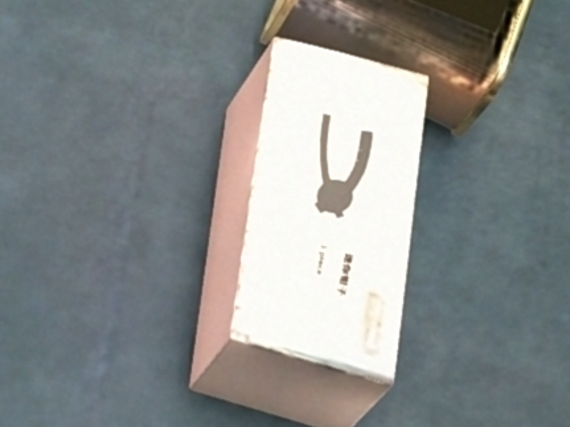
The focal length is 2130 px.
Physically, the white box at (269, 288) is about 0.14 m in length.
